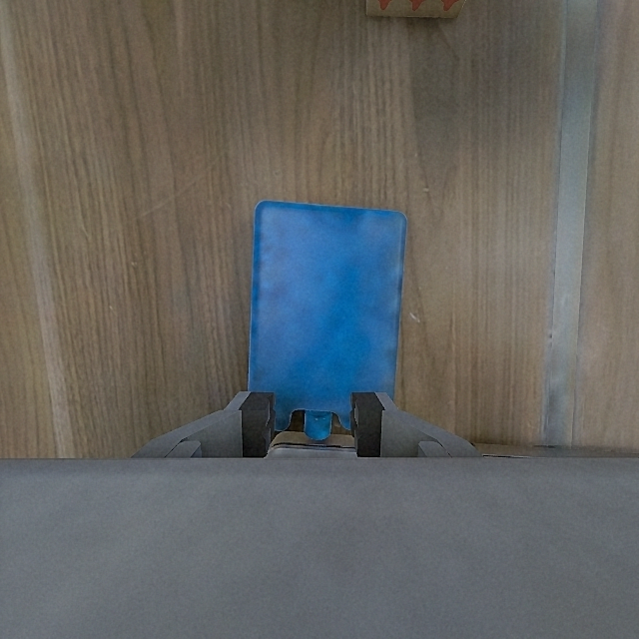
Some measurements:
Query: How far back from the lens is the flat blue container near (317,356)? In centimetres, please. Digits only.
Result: 11.8
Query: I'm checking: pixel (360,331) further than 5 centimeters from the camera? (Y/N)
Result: Y
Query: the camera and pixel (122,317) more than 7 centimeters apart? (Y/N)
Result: Y
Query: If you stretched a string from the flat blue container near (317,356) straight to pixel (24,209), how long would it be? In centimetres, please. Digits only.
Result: 21.0
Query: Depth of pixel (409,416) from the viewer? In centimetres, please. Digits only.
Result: 6.6
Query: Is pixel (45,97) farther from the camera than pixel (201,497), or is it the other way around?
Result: pixel (45,97)
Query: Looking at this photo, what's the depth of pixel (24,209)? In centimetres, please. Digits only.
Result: 13.0
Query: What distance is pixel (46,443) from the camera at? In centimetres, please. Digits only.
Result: 14.3
